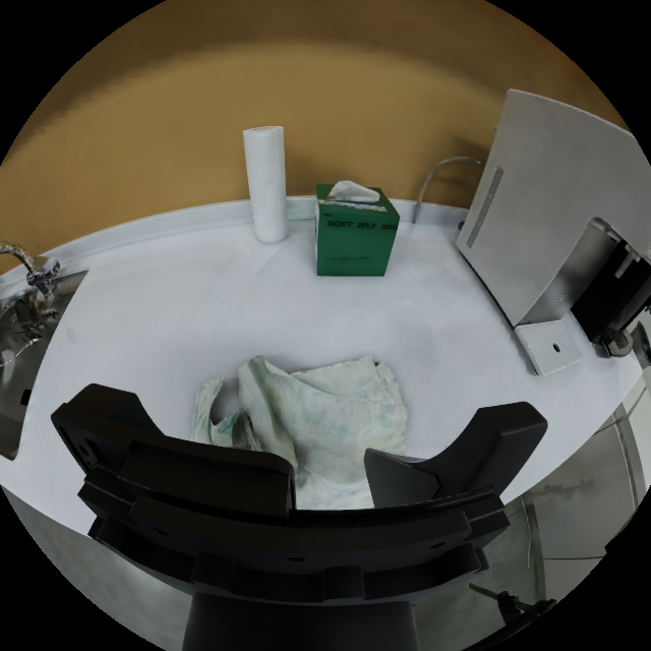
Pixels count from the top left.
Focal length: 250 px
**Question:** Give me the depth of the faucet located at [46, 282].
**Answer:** Depth: 346 mm.

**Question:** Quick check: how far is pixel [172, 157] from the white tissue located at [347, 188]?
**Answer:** About 379 mm.

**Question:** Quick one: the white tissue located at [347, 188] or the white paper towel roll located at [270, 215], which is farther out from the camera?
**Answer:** The white paper towel roll lies farther out.

